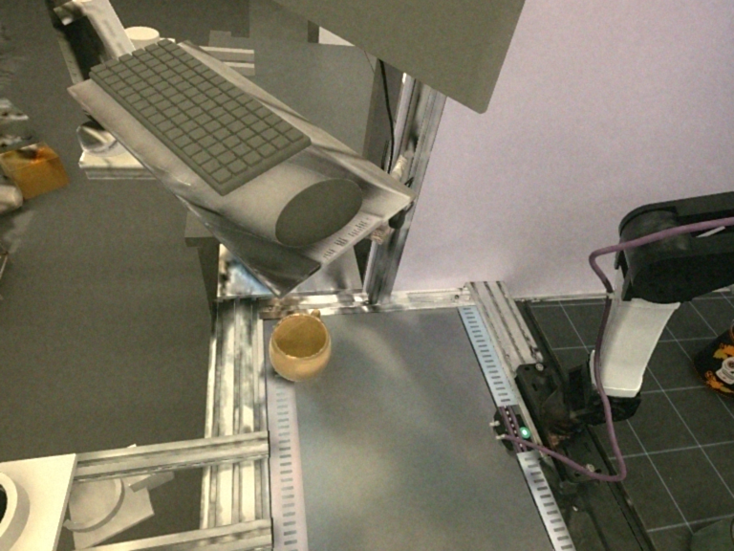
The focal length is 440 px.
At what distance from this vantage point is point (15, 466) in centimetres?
54.5

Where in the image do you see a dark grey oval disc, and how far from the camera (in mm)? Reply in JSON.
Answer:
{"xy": [323, 219], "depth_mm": 407}

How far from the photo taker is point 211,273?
3.253 feet

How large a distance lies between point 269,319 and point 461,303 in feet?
1.25

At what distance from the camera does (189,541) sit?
0.53 metres

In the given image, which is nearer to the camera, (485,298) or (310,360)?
(310,360)

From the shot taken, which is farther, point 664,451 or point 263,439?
point 664,451

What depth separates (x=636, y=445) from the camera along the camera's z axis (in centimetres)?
72.9

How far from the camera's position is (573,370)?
0.68 metres

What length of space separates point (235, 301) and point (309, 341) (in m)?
0.17

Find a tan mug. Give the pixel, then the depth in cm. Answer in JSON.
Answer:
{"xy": [290, 350], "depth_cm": 74.9}

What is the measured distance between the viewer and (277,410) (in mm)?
681

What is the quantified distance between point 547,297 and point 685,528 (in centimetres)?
47.9

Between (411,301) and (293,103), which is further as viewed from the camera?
(293,103)

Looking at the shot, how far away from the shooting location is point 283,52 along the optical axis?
157.7 centimetres

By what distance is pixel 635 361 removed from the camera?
1.791 feet

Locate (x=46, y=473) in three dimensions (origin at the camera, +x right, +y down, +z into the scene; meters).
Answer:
(-0.401, 0.248, 0.544)

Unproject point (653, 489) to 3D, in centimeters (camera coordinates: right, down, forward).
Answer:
(44.9, 33.5, 68.3)
